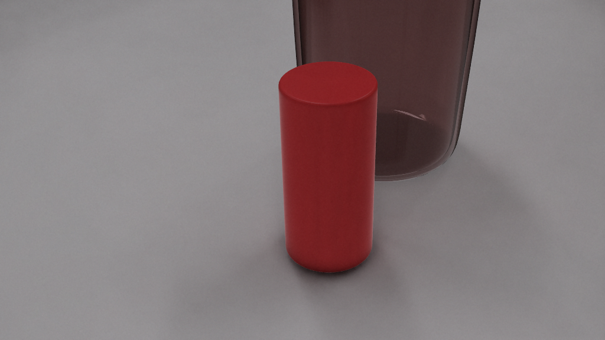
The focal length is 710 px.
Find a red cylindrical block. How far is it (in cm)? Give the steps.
Position in the image: (327, 175)
Edges: (327, 61), (327, 272)
Size in pixels = 272 - 61 = 211 px
Real size: about 6.4 cm
Depth = focal length * real size / size in pixels = 710 * 6.4 / 211 = 21.5 cm
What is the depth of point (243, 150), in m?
0.279
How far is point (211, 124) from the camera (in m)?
0.298
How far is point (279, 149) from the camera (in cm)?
28.0
